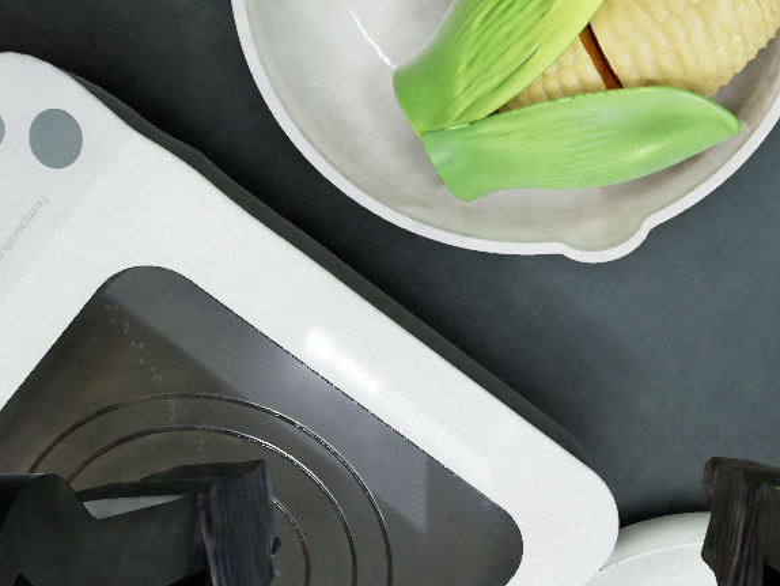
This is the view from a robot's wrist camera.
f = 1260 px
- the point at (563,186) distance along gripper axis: 7 centimeters
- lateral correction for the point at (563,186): right
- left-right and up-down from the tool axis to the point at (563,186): right: 1 centimeter and up: 4 centimeters
